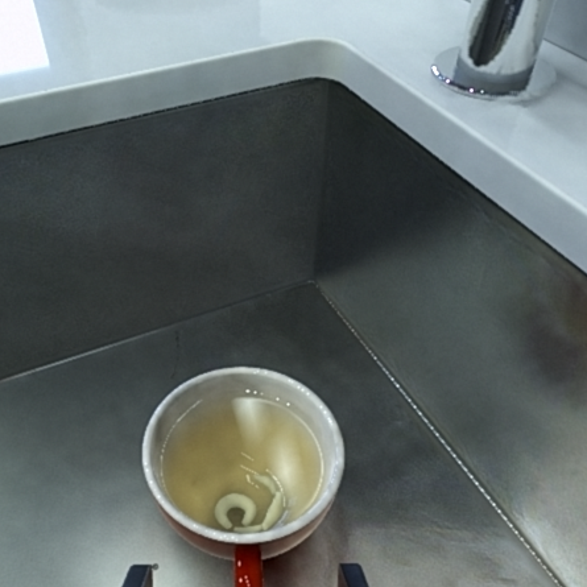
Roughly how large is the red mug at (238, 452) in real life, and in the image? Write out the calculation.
Physical span ≈ 9.4 cm
Edges: (187, 382), (303, 540)
Span in the image = √((303 − 187)² + (540 − 382)²) = 196 px
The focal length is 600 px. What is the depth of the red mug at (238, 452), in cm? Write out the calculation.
Distance = focal length × physical span / span in the image = 600 × 9.4 / 196 = 28.8 cm
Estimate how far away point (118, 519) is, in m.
0.32
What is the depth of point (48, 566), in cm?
30.7
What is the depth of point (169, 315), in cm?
40.3
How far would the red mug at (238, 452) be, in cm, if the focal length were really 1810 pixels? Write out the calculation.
Distance = focal length × physical span / span in the image = 1810 × 9.4 / 196 = 86.8 cm
